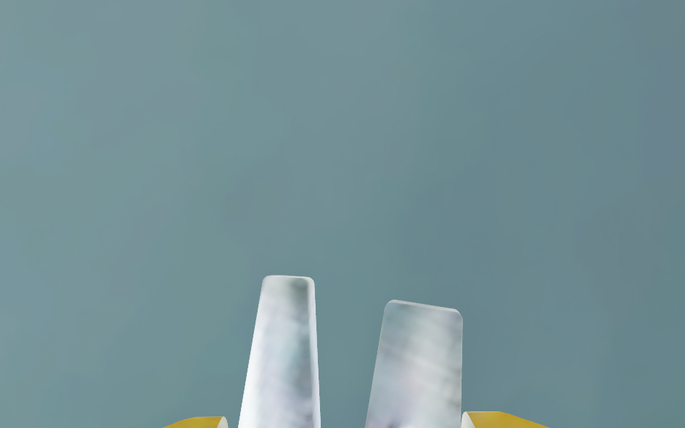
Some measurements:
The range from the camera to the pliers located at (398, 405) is 88 mm.
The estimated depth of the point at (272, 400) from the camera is 89 mm.
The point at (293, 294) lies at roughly 90 mm from the camera.
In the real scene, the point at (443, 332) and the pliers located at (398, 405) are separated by 11 mm, point to point.
